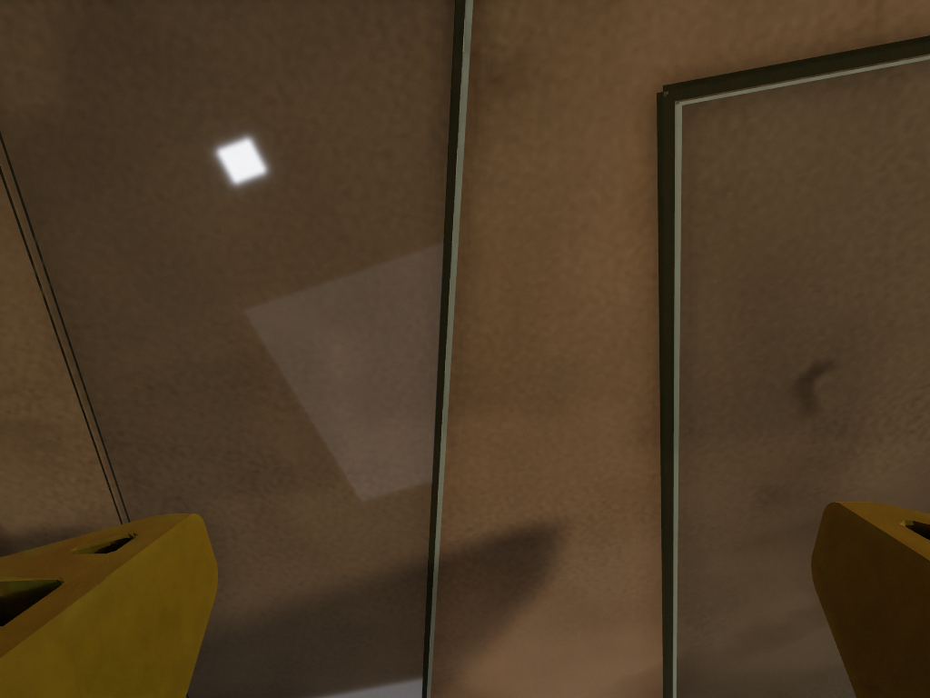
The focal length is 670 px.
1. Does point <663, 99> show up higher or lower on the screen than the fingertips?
higher
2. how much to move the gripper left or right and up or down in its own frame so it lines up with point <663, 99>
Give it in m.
0.017 metres to the right / 0.057 metres up
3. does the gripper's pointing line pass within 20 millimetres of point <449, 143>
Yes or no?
no
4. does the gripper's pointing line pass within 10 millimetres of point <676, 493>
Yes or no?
no
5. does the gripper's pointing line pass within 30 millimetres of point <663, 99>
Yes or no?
no
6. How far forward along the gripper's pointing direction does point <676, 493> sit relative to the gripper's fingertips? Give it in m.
0.017 metres
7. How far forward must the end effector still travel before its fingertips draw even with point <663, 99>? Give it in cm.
1.1 centimetres
